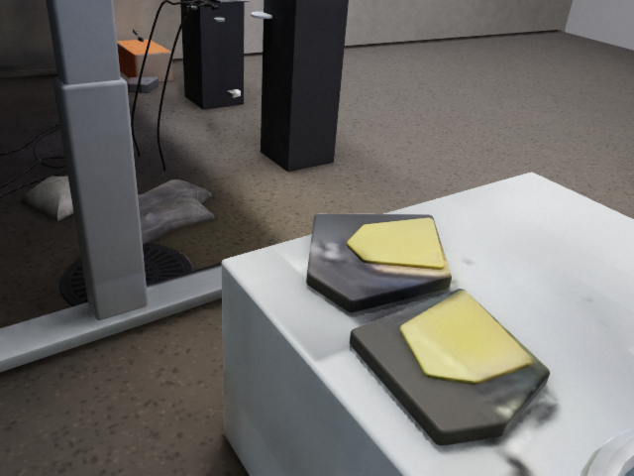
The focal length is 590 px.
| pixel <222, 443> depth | 2.4 ft |
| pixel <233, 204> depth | 4.3 ft |
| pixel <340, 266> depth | 2.0 ft |
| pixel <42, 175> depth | 4.4 ft |
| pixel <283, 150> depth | 4.8 ft |
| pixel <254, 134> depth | 5.5 ft |
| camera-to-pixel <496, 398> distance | 1.5 ft |
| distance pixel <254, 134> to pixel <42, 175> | 1.9 ft |
